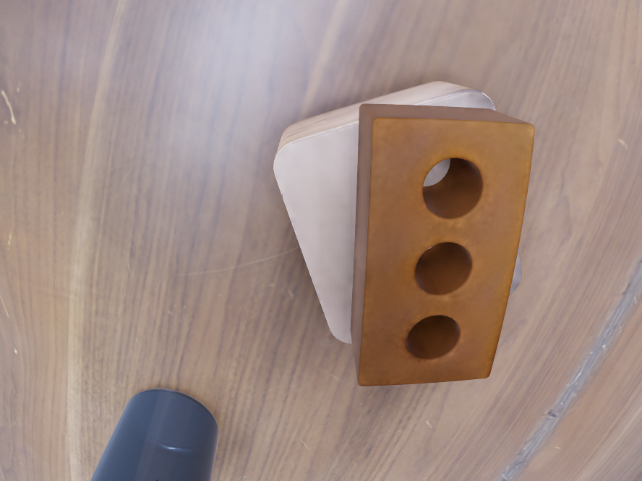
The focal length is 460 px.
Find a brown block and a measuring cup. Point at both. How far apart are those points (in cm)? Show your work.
Brown block: pixel (412, 308), depth ≈ 15.5 cm
Measuring cup: pixel (145, 458), depth ≈ 21.5 cm
Difference across the image ≈ 16.3 cm
Depth difference = 21.5 - 15.5 = 6.0 cm
Total distance = √(difference across the image² + depth difference²) = √(16.3² + 6.0²) = 17.4 cm
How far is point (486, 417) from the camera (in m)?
0.293
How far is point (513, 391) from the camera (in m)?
0.285
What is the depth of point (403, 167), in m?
0.139
